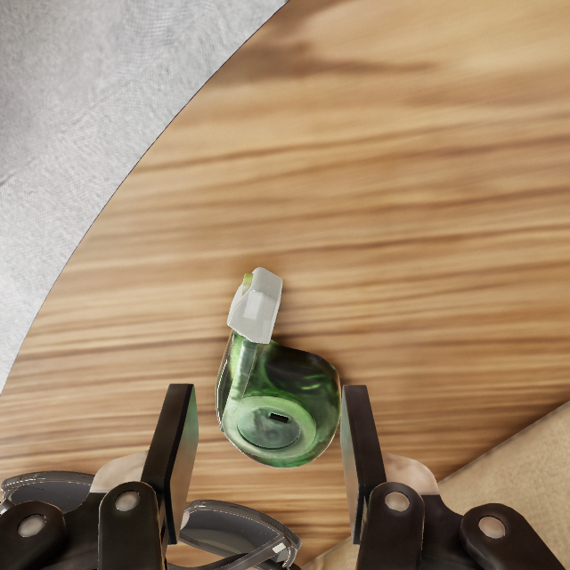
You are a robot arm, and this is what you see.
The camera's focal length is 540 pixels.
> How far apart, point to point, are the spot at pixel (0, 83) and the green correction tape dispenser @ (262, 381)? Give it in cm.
63.5 cm.
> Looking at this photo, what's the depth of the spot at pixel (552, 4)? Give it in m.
0.115 m.
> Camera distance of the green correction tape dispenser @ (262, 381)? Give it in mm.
177 mm.
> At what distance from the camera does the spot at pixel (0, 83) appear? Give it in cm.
64.4 cm.
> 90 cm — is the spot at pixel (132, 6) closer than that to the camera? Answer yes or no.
Yes.
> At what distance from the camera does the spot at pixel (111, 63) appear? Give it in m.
0.599 m.
